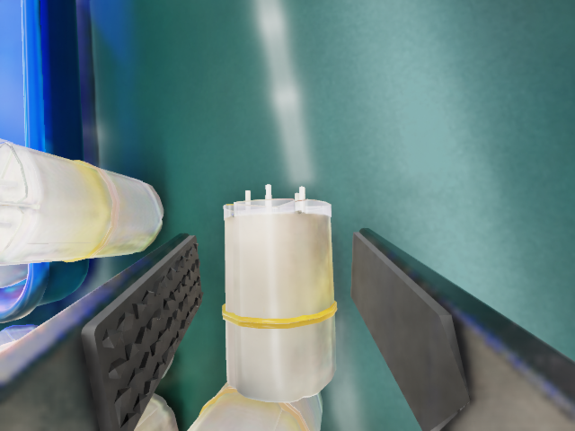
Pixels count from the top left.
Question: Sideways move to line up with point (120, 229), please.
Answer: For point (120, 229): 63 mm to the left.

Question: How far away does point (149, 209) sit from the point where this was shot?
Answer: Somewhere near 118 mm.

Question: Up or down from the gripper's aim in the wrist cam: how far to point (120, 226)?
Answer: About 10 mm up.

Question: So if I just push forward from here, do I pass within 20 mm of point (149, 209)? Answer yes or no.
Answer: No.

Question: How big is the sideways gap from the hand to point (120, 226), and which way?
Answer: 63 mm to the left, roughly.

